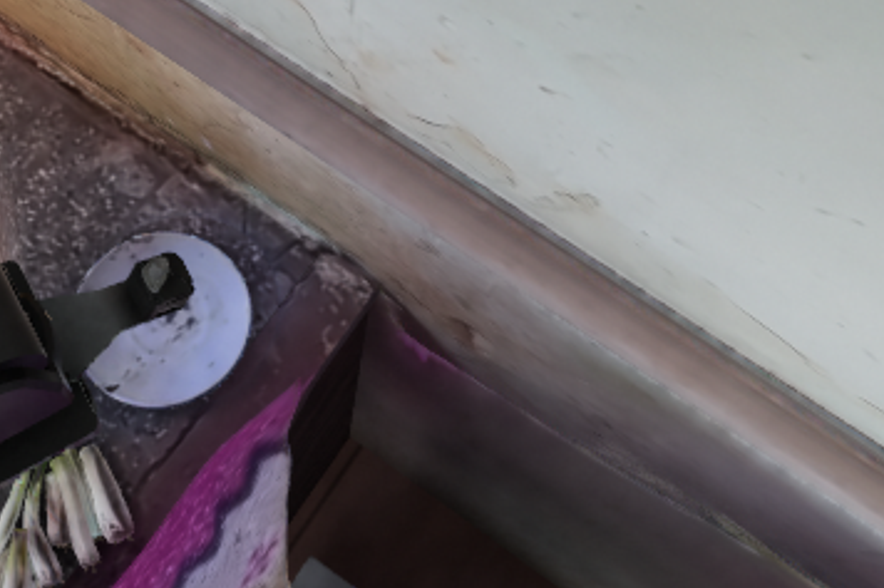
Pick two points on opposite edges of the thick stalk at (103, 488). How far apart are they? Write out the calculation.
Real size ≈ 5.8 cm
Edge pixels: (89, 444), (121, 540)
Size in the image = sqrt((121 - 89)^2 + (540 - 444)^2) = 101 px
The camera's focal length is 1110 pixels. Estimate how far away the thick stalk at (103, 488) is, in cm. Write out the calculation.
Depth = focal length * real size / size in the image = 1110 * 5.8 / 101 = 63.7 cm
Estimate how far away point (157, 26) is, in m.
0.472
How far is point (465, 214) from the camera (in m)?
0.445
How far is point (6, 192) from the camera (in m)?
0.723
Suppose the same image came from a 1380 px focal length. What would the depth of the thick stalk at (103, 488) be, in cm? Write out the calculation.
Depth = focal length * real size / size in the image = 1380 * 5.8 / 101 = 79.2 cm
